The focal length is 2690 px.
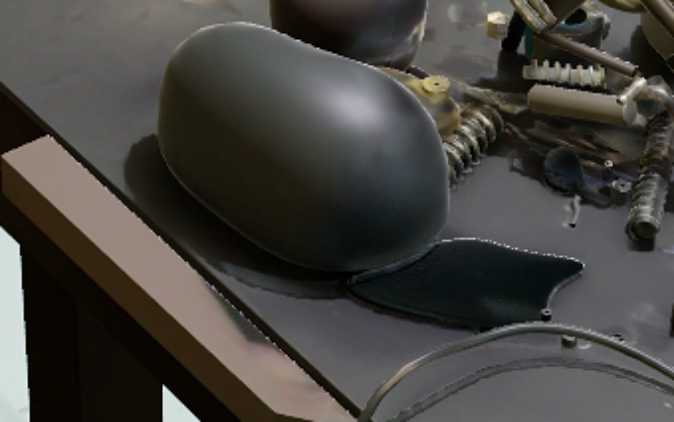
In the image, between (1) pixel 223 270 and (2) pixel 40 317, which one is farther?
(2) pixel 40 317

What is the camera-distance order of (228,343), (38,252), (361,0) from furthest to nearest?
(38,252) → (361,0) → (228,343)

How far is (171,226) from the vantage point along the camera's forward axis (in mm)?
1080

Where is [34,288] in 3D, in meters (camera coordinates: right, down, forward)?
(-0.145, 0.037, 1.296)

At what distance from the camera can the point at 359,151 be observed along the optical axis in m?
1.024

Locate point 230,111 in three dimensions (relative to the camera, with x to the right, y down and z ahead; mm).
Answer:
(-41, -38, 1044)

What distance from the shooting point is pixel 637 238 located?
1075 mm

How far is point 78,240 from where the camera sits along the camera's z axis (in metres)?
1.085

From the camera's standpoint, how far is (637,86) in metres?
1.074

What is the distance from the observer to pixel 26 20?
47.00 inches

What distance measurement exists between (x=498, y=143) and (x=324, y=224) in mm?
125

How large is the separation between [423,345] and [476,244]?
2.29 inches

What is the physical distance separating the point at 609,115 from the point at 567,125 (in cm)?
6.6

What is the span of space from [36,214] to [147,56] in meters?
0.103

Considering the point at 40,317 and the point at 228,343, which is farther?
the point at 40,317

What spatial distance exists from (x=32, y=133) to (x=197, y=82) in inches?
5.53

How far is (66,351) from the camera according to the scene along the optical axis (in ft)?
4.241

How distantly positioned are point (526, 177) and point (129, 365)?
283 mm

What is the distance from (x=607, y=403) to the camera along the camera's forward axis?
1003 mm

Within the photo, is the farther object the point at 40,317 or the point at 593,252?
the point at 40,317

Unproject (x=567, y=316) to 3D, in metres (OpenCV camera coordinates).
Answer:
(0.089, 0.040, 1.042)

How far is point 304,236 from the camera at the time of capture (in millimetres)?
1039

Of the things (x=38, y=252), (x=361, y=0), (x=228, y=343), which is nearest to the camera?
(x=228, y=343)
